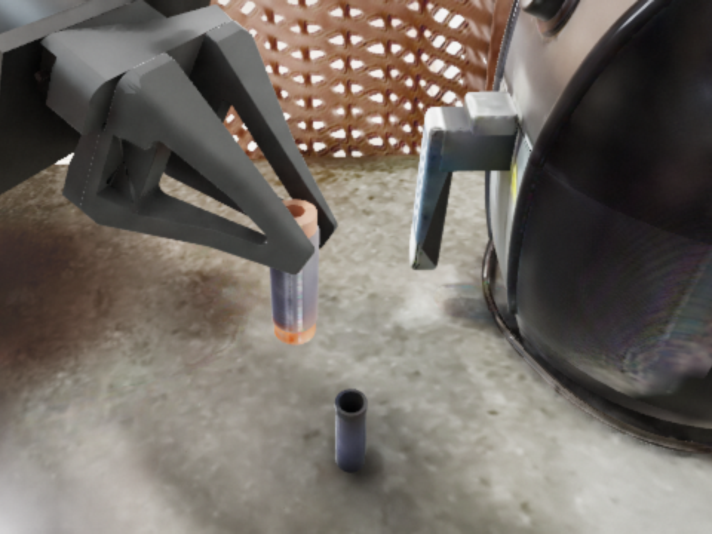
Question: What's the camera's distance to the small dark tube at (x=353, y=401)?
Answer: 36 cm.

Question: What's the distance to the spot at (x=620, y=31) from the camera position?
Answer: 28 cm.

Question: Out of the spot at (x=244, y=187) and the spot at (x=644, y=157), which is closer in?
Answer: The spot at (x=244, y=187).

